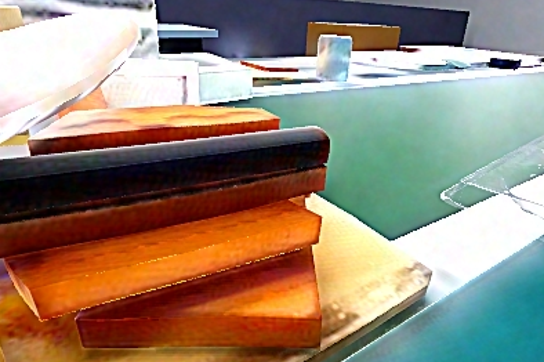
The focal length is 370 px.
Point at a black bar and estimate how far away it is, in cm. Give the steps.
Position in the image: (160, 169)
Endpoints: (124, 146), (132, 194)
Apparent span = √((132 - 124)² + (194 - 146)²) = 49 px
Actual span ≈ 1.9 cm
Depth = focal length × actual span / apparent span = 370 × 1.9 / 49 = 14.3 cm
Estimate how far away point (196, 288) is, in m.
0.135
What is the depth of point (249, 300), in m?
0.130
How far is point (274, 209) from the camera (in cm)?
15.9
